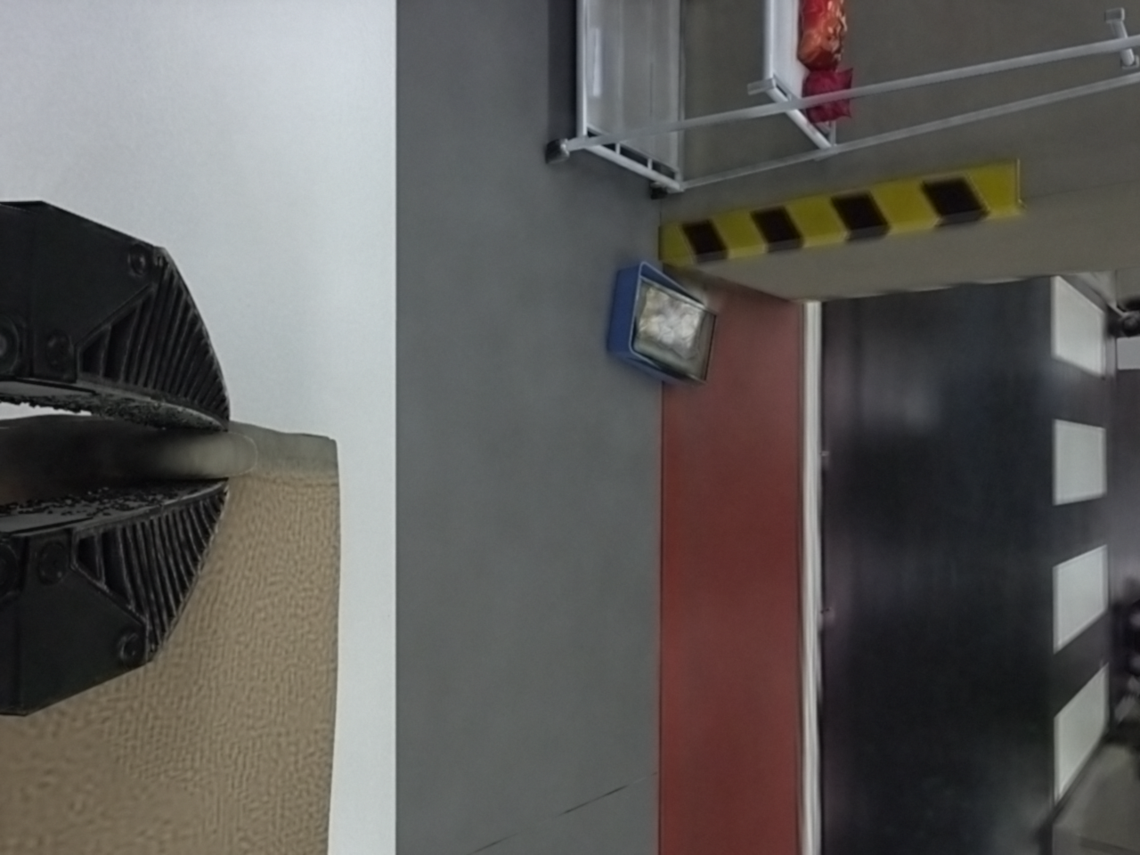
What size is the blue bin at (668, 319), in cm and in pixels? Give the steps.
Real span ≈ 23.0 cm
Opposite edges: (655, 376), (670, 278)
Apparent span = √((670 − 655)² + (376 − 278)²) = 99 px
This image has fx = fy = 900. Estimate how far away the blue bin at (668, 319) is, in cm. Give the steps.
Depth = focal length × real span ÷ apparent span = 900 × 23.0 ÷ 99 = 209.1 cm
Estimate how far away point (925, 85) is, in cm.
148.2
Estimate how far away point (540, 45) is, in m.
1.86
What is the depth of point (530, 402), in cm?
181.9
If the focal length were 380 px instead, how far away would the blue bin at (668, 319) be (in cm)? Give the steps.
Depth = focal length × real span ÷ apparent span = 380 × 23.0 ÷ 99 = 88.3 cm
